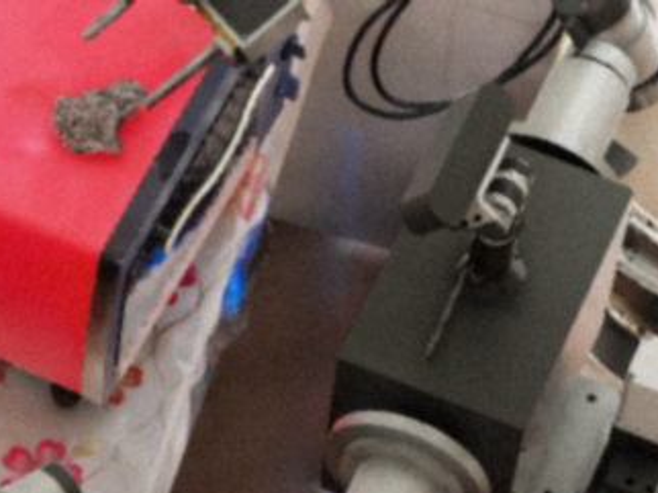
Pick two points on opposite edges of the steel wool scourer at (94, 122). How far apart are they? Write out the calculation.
True span ≈ 8.3 cm
Edges: (56, 132), (134, 113)
Span in the image = √((134 - 56)² + (132 - 113)²) = 80 px
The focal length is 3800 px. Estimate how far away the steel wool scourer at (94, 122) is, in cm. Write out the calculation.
Distance = focal length · true span / span in the image = 3800 · 8.3 / 80 = 394.3 cm
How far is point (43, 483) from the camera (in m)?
3.338
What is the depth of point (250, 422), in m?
4.934
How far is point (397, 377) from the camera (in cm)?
336.7
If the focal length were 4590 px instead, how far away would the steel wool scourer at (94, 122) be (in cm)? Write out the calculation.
Distance = focal length · true span / span in the image = 4590 · 8.3 / 80 = 476.2 cm
